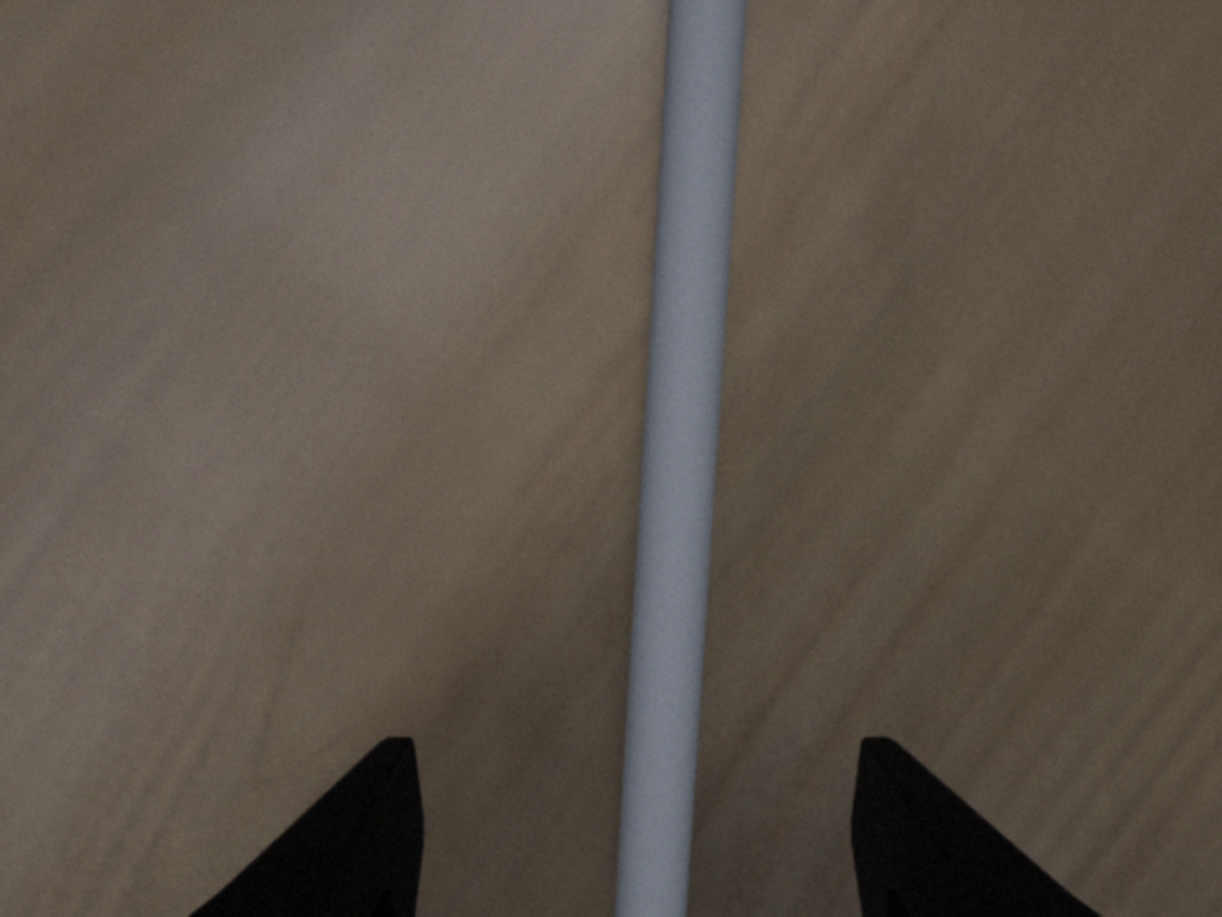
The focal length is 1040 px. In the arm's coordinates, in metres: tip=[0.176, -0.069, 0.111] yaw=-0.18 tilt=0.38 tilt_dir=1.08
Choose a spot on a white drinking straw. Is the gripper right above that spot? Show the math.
White drinking straw: pixel (716, 88)
Going straight down, the gripper lands at: (586, 625)
Error right in the picture: about 0.020 m
Error up in the picture: about 0.084 m
Picture right, in the arm's axes = (cos(yaw), sin(yaw)) = (cos(-0.18), sin(-0.18)) = (0.984, -0.179)
Picture up, in the arm's axes = (-sin(yaw), cos(yaw)) = (0.179, 0.984)
Move = error right * picture right + error up * picture up = 0.020 * (0.984, -0.179) + 0.084 * (0.179, 0.984) = (0.035, 0.079) m
Goal = tip + move = (0.176, -0.069) + (0.035, 0.079) = (0.211, 0.010) m
Distance to move = sqrt(0.035^2 + 0.079^2) = 0.086 m
Lined up (within 0.02 m)? 0.086 >= 0.02, so no
